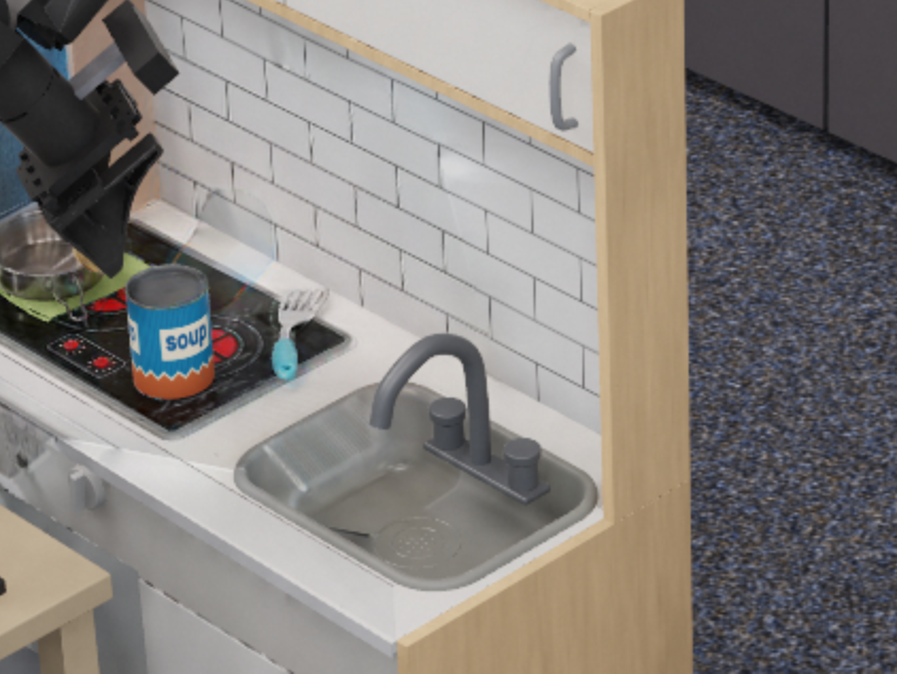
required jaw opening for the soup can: 0.06 m
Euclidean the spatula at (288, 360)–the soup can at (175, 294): 0.11 m
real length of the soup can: 0.10 m
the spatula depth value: 3.31 m
